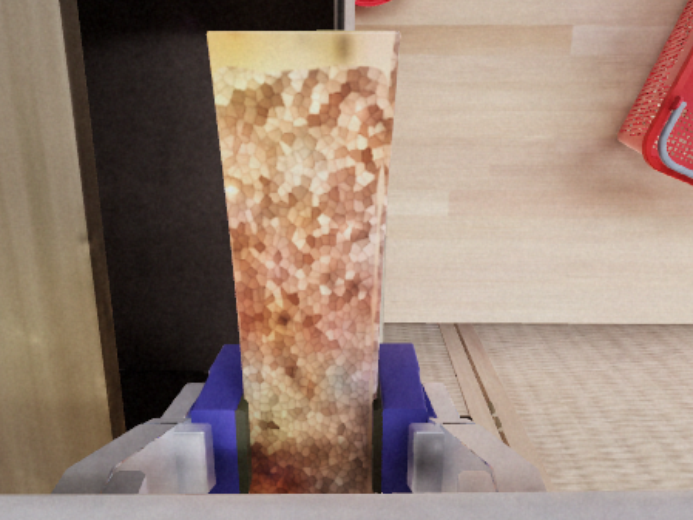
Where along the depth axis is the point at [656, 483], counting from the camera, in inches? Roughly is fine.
Roughly 20 inches.
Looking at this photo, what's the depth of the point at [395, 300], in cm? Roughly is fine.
I'd say 74 centimetres.
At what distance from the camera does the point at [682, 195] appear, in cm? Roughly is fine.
Maybe 70 centimetres.
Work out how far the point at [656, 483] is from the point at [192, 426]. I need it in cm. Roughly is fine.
It's about 54 centimetres.
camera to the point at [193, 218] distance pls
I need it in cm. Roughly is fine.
45 centimetres, roughly.
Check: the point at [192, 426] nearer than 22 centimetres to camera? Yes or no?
yes
